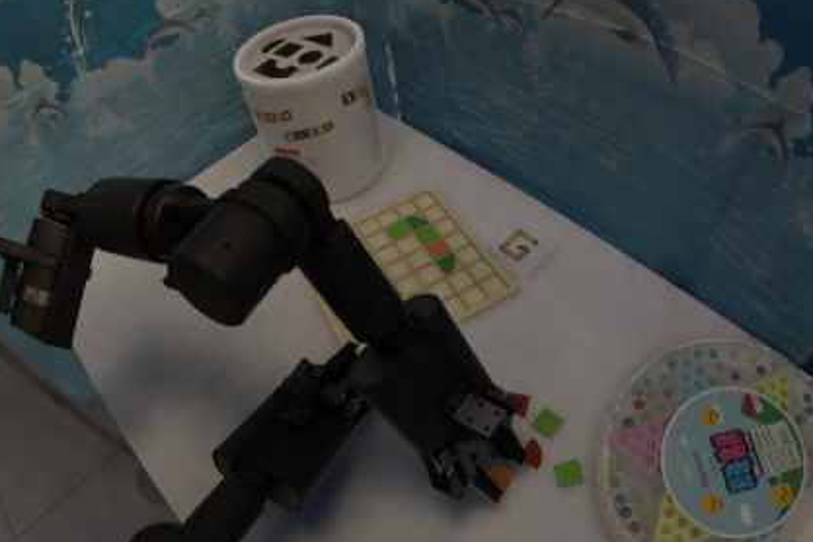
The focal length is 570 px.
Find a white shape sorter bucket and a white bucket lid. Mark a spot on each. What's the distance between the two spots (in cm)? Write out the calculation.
White shape sorter bucket: pixel (328, 123), depth ≈ 72.3 cm
White bucket lid: pixel (351, 34), depth ≈ 74.4 cm
Difference across the image ≈ 13.4 cm
Depth difference = 74.4 − 72.3 = 2.1 cm
Distance = √(difference across the image² + depth difference²) = √(13.4² + 2.1²) = 13.6 cm
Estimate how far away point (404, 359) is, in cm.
41.4
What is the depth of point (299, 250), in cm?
34.3
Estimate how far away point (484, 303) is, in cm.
68.2
